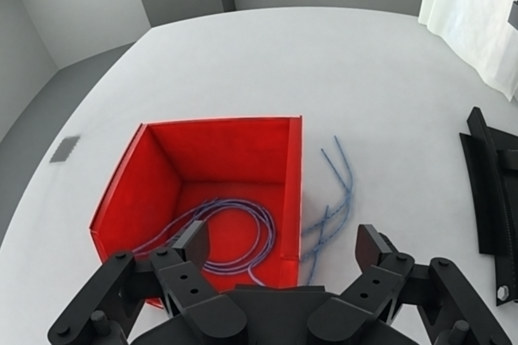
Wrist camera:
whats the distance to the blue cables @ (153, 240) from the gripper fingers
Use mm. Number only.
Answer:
227
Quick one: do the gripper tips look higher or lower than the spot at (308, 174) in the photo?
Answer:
lower
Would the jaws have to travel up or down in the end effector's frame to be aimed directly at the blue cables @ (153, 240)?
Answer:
down
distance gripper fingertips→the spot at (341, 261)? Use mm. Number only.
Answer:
209
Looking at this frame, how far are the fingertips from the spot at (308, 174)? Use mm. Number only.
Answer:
274
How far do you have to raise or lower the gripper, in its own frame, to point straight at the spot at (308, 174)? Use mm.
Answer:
19 down
